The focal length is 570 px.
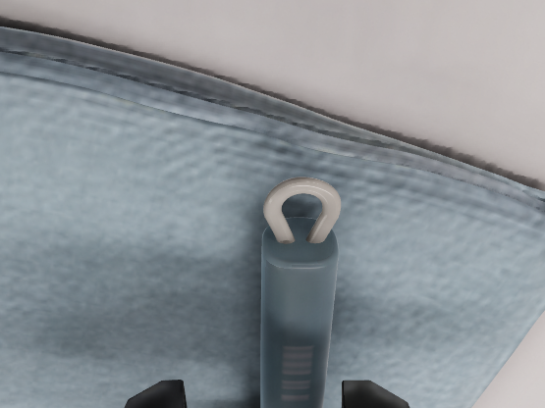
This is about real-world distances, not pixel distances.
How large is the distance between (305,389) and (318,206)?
0.036 metres

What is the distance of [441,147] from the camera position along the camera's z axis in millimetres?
113

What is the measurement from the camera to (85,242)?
11.0 cm

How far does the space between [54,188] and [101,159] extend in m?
0.011

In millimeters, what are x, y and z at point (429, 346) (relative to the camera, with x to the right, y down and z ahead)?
(35, 32, 128)

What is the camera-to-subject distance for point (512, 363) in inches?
5.76

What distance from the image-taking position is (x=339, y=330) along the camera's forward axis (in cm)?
12.4

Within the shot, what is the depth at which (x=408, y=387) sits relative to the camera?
0.136 metres

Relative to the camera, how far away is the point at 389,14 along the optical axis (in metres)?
0.099

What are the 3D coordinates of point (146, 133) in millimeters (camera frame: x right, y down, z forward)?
(-22, -12, 100)

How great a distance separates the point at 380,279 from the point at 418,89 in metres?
0.038

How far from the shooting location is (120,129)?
0.099 m

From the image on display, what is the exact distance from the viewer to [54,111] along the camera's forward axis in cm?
9.6

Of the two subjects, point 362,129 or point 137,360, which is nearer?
point 362,129

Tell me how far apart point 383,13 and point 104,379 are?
0.332ft

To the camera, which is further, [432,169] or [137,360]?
[137,360]
